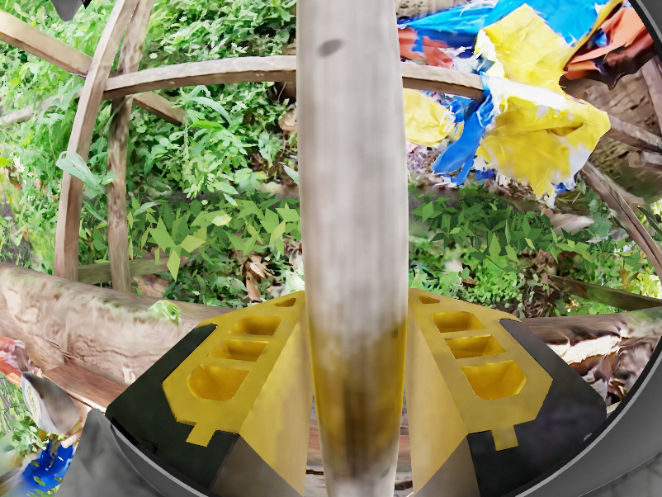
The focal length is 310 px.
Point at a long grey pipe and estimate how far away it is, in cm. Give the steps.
Location: (336, 269)
Endpoints: (300, 221), (408, 217)
Size in the image = sqrt((408 - 300)^2 + (221 - 217)^2) = 108 px
Real size: about 2.5 cm
Distance = focal length * real size / size in the image = 310 * 2.5 / 108 = 7.2 cm
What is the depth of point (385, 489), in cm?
8.0
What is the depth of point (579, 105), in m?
0.46
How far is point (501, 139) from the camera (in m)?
0.70
